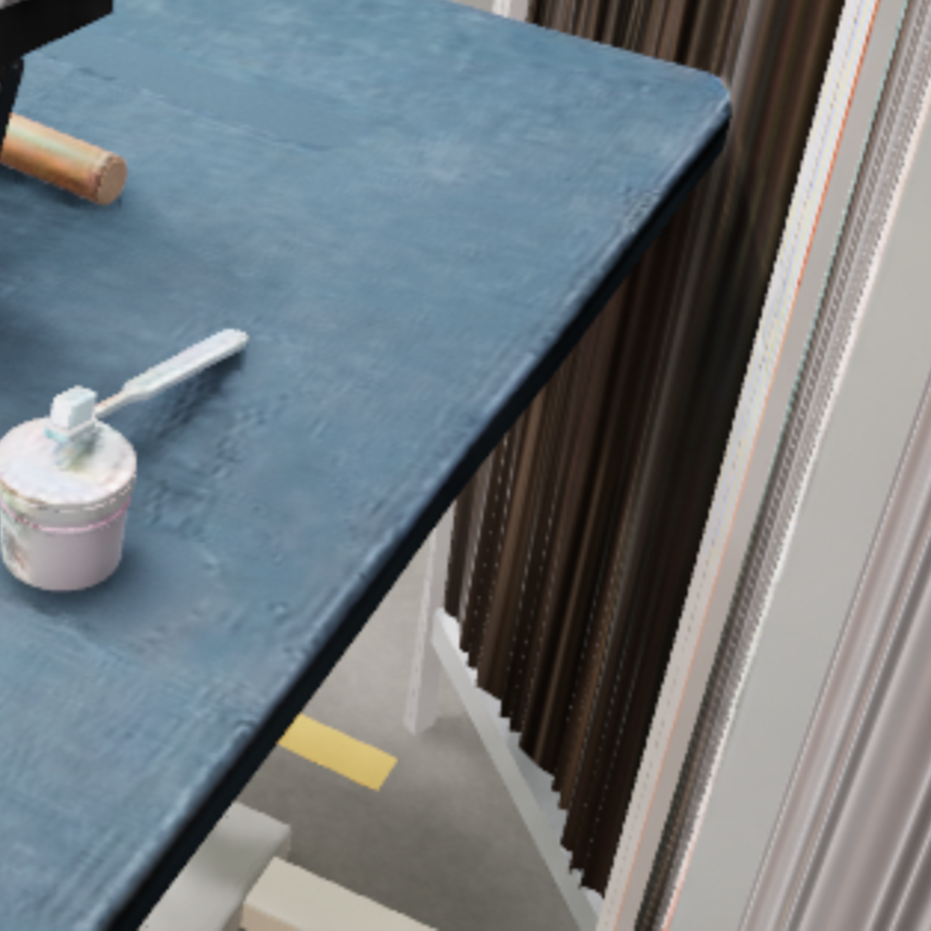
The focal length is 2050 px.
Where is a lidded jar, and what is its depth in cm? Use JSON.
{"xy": [57, 552], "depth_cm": 76.2}
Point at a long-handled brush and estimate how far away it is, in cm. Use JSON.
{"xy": [84, 416], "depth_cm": 76.5}
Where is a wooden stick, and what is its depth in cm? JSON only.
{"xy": [45, 161], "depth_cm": 101.0}
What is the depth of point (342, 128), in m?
1.10
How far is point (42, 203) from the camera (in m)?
1.01
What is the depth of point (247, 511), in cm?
82.4
